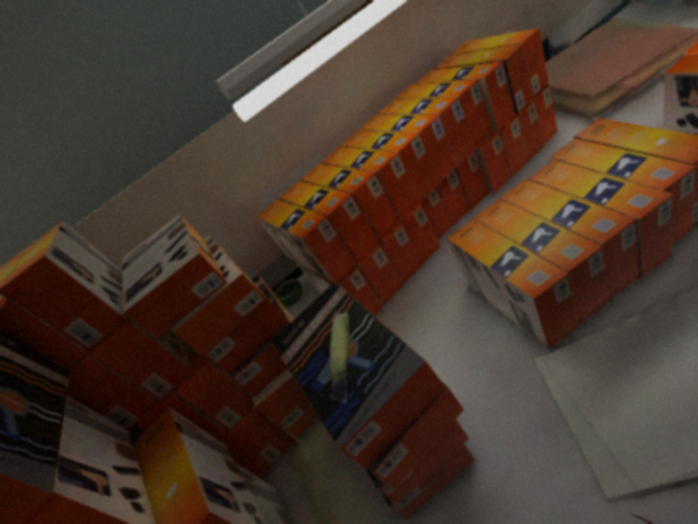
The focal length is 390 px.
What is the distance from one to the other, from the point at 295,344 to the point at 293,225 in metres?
0.244

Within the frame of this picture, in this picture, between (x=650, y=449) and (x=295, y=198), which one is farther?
(x=295, y=198)

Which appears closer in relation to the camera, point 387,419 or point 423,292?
point 387,419

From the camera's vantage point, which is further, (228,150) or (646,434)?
(228,150)

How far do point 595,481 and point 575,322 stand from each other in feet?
0.640

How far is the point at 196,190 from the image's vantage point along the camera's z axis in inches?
30.76

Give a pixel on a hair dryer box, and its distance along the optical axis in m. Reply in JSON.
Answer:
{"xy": [472, 115], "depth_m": 0.734}

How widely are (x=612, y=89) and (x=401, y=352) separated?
0.846 m

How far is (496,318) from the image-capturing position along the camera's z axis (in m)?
0.608

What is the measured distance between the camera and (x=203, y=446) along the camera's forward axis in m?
0.479

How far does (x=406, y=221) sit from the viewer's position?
0.714m

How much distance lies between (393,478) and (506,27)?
1072 mm

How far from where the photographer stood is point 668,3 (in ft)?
3.129

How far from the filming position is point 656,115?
29.86 inches

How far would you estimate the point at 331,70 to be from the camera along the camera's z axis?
82.2cm

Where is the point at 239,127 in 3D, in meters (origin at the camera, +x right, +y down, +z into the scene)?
(-0.219, -0.268, 0.776)

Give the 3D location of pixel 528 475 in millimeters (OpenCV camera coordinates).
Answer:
(205, 244, 445)

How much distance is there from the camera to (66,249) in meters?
0.482

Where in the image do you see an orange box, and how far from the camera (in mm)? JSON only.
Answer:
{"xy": [664, 138], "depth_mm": 552}
